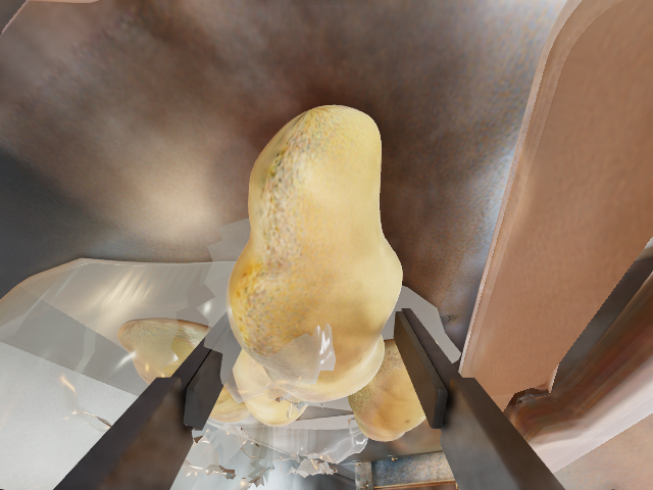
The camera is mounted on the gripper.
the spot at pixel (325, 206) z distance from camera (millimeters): 68
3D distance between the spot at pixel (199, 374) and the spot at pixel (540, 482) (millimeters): 82
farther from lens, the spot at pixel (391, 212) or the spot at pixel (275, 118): spot at pixel (391, 212)
